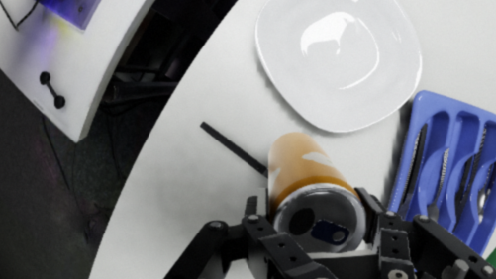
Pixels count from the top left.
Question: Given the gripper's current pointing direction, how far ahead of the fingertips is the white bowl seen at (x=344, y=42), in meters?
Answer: 0.19 meters

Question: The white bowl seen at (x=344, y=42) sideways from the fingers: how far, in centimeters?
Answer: Right by 7 centimeters

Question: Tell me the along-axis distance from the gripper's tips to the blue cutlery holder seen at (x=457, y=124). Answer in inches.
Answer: 7 inches

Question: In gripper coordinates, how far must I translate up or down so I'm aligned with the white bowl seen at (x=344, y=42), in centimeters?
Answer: Up by 14 centimeters

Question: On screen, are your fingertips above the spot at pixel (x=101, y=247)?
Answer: Yes

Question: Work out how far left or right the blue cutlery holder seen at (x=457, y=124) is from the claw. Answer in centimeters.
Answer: Right by 29 centimeters

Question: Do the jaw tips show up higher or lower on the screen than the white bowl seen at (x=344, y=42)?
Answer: Lower

